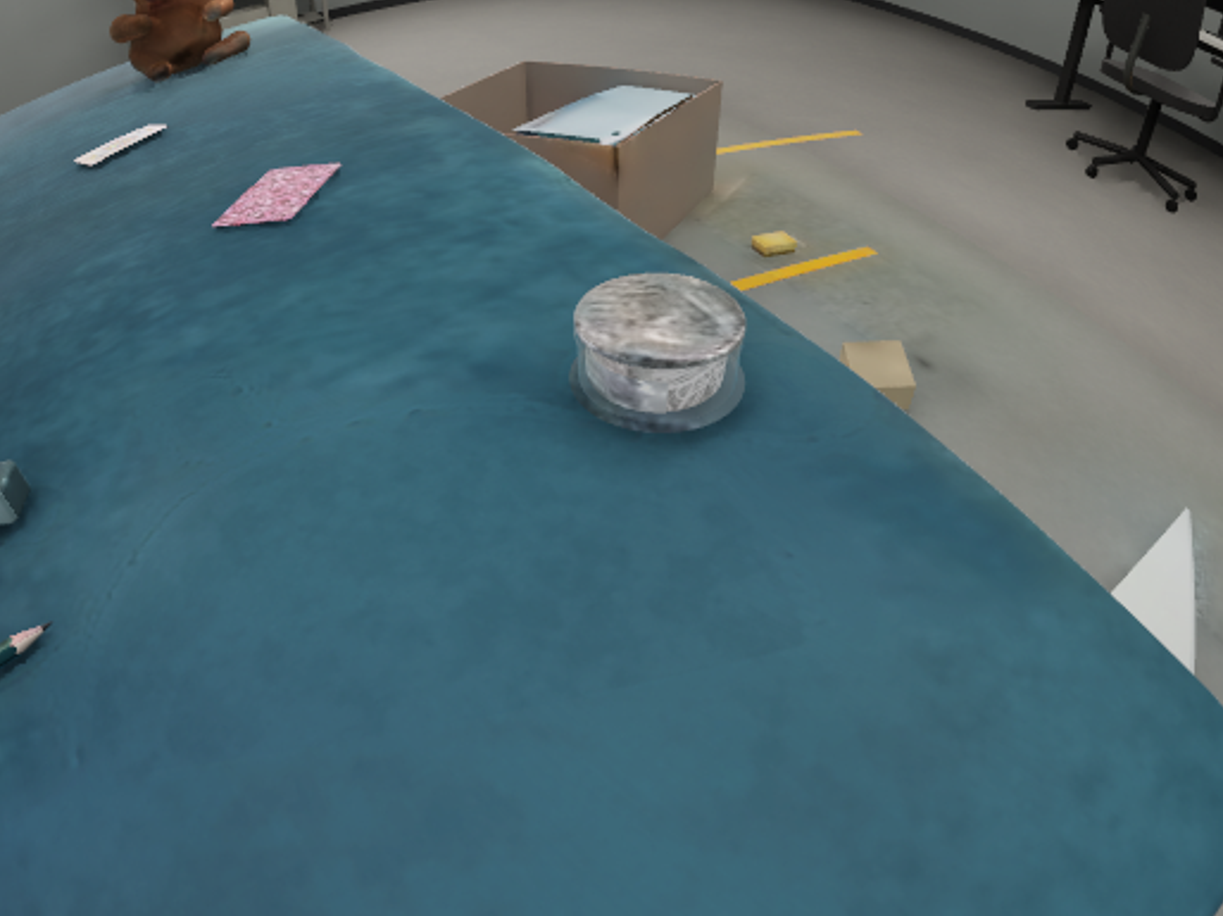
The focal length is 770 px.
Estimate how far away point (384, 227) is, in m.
0.366
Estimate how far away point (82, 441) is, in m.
0.251
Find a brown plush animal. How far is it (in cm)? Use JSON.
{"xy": [174, 10], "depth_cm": 61.8}
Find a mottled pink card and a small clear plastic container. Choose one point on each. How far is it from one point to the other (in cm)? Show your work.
Mottled pink card: pixel (286, 203), depth ≈ 38.6 cm
Small clear plastic container: pixel (672, 412), depth ≈ 26.2 cm
Offset in the image plane ≈ 27.7 cm
Depth offset = 38.6 − 26.2 = 12.4 cm
Straight-line distance = √(offset in the image plane² + depth offset²) = √(27.7² + 12.4²) = 30.3 cm
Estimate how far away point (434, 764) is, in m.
0.180
